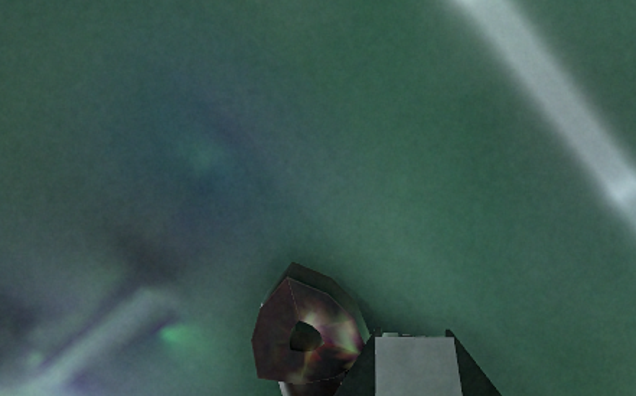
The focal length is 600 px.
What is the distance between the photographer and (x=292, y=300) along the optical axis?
0.090 m

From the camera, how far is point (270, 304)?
90mm

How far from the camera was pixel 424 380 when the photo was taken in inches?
3.29

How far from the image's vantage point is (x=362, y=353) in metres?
0.089

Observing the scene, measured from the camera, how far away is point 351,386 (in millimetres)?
84

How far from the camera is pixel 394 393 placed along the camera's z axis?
0.082 meters

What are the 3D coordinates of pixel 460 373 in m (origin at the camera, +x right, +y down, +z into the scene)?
(0.021, 0.026, 0.085)

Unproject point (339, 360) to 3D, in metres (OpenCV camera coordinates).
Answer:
(0.003, 0.025, 0.092)

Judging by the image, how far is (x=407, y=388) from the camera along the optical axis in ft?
0.272

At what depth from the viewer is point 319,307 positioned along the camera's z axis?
0.090 m

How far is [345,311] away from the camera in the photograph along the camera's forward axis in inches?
3.53

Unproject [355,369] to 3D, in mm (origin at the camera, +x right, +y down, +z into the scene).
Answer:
(5, 25, 87)

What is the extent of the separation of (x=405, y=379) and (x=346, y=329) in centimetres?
1.2

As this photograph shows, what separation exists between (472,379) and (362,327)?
0.74 inches
